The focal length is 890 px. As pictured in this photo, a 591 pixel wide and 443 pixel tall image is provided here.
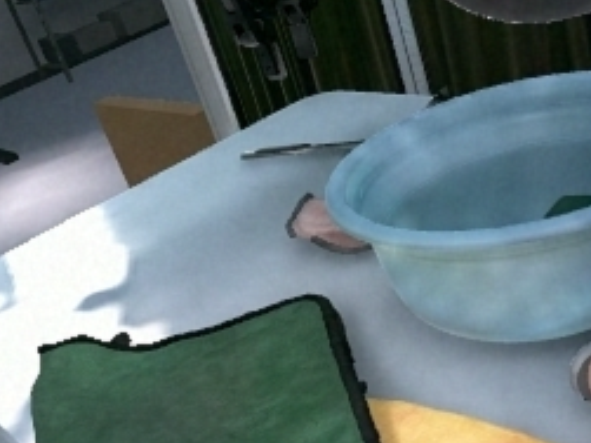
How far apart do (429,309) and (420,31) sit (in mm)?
695

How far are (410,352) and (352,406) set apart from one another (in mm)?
104

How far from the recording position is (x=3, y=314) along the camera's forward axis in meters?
0.847

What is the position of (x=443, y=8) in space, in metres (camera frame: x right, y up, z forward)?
(0.188, 0.269, 1.134)

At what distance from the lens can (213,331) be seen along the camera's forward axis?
0.656 metres

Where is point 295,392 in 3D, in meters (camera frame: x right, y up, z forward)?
(0.000, -0.104, 0.538)

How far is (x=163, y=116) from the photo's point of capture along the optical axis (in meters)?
1.879

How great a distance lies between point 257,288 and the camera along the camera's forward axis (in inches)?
28.67

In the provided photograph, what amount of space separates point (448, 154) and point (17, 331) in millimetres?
412

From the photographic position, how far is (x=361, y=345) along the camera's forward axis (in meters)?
0.602

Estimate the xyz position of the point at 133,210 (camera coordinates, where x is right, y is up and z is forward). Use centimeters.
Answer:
(-17.9, 1.1, 99.6)

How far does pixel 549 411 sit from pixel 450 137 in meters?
0.262

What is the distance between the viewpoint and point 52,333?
2.543 ft

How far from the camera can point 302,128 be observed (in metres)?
1.072

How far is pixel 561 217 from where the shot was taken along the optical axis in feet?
1.509

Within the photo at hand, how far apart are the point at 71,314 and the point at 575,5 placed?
0.622 metres

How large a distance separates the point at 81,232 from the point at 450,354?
21.53 inches

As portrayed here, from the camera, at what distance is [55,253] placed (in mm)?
952
